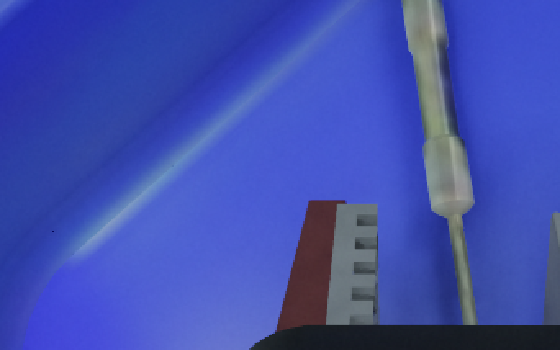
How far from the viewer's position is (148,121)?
0.17 m

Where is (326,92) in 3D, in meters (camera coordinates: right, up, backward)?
(0.007, 0.012, -0.168)

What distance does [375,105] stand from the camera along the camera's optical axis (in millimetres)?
165

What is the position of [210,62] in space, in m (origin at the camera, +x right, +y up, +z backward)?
(-0.010, 0.016, -0.167)

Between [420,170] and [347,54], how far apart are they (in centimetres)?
2.1

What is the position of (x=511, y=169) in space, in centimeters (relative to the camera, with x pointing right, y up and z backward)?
(3.2, 0.1, -15.7)

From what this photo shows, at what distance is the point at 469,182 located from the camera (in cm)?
15.4

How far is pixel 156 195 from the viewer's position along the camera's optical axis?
6.71 inches

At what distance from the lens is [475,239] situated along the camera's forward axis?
6.15 inches

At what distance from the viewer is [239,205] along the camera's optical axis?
0.546ft

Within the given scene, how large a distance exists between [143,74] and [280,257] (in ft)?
0.10

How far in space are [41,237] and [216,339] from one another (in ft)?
0.10

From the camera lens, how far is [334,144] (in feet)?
0.54

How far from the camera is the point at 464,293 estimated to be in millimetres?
151

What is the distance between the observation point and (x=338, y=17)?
0.558ft

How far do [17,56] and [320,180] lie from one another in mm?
45
